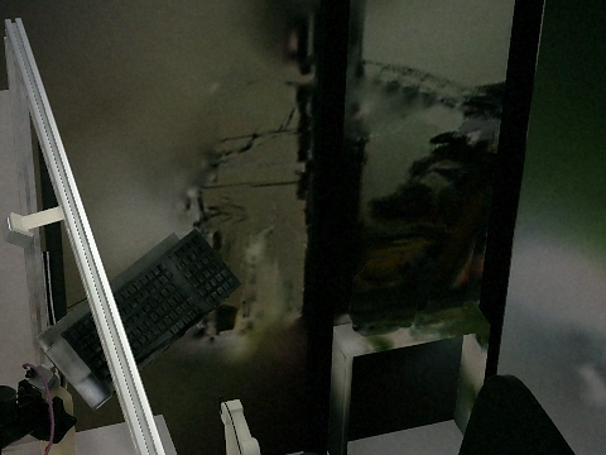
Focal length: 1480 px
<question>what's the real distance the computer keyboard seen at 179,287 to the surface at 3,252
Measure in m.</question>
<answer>0.39 meters or so.</answer>
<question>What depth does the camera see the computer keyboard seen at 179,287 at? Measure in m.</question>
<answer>Approximately 3.13 meters.</answer>
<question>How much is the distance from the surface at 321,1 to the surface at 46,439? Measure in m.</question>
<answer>The distance is about 1.24 meters.</answer>
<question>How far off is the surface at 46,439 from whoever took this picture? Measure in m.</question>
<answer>2.99 meters, roughly.</answer>
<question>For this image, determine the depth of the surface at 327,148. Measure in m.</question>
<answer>Around 3.74 meters.</answer>
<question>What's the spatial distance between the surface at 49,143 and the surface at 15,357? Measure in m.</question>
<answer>Estimated: 0.88 meters.</answer>
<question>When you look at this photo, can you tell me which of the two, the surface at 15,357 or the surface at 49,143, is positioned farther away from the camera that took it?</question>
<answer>The surface at 15,357 is the more distant one.</answer>
